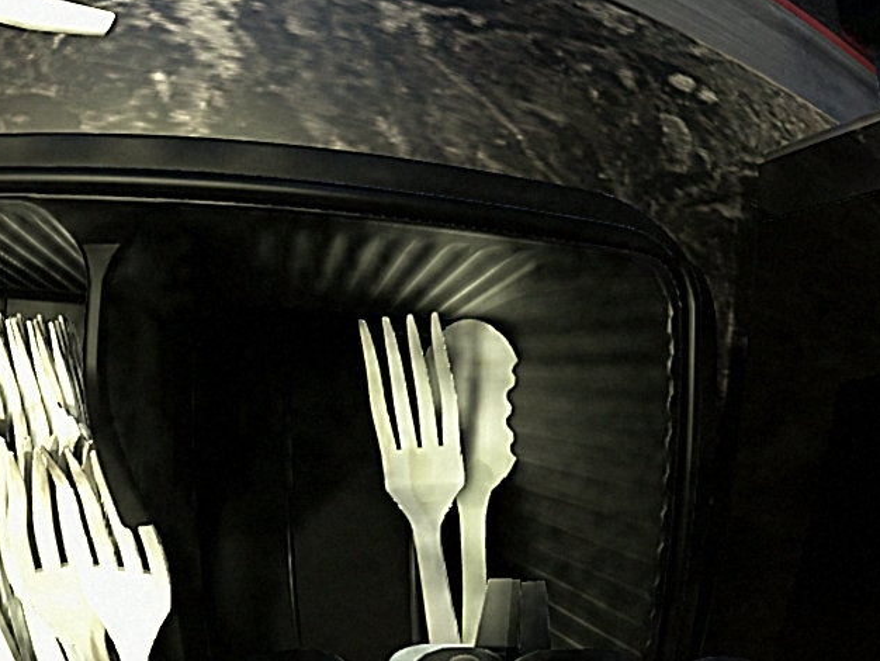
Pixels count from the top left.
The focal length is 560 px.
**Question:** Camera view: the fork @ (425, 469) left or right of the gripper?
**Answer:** left

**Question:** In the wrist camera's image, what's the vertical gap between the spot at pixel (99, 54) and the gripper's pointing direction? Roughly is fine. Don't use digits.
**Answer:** up fifteen centimetres

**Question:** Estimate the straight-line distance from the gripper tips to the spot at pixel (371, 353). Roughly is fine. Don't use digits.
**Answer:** eight centimetres

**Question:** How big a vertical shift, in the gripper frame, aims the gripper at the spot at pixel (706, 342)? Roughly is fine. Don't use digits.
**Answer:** up six centimetres

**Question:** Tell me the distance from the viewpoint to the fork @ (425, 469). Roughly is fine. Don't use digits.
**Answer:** sixteen centimetres

